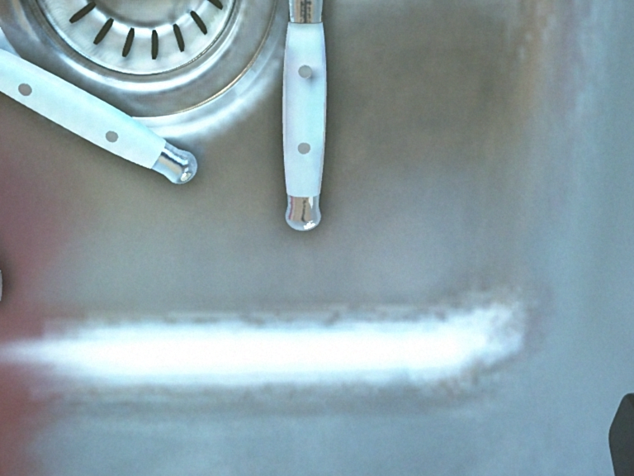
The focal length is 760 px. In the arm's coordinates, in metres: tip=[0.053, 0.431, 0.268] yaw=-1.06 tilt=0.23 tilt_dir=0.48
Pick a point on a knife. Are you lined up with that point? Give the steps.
Knife: at (303, 201)
Going straight down, the gripper lands at: (306, 53)
Offset right in the image ≈ -0.002 m
Offset up in the image ≈ -0.061 m
Image right, in the arm's axes = (cos(yaw), sin(yaw)) = (cos(-1.06), sin(-1.06)) = (0.489, -0.872)
Image up, in the arm's axes = (-sin(yaw), cos(yaw)) = (0.872, 0.489)
Move = offset right × image right + offset up × image up = -0.002 × (0.489, -0.872) + (-0.061) × (0.872, 0.489) = (-0.054, -0.028) m
Goal = tip + move = (0.053, 0.431) + (-0.054, -0.028) = (-0.001, 0.403) m
Length of the move = √((-0.054)² + (-0.028)²) = 0.061 m
Lined up (within 0.02 m)? 0.061 ≥ 0.02, so no
